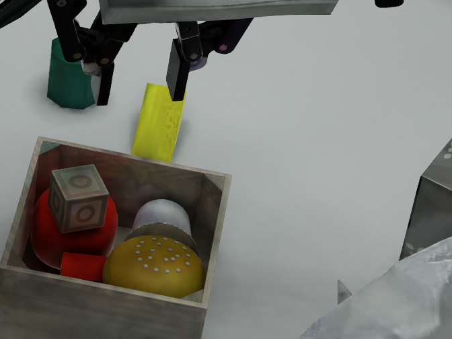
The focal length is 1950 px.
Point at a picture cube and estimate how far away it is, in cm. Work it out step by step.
Position in the image: (90, 195)
Opposite edges: (72, 167), (83, 229)
Span in pixels = √((83 − 72)² + (229 − 167)²) = 63 px
True span ≈ 4.0 cm
Distance from the camera = focal length × true span / span in pixels = 1950 × 4.0 / 63 = 123.8 cm
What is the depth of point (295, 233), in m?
1.33
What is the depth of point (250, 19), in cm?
121.1
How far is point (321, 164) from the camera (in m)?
1.39
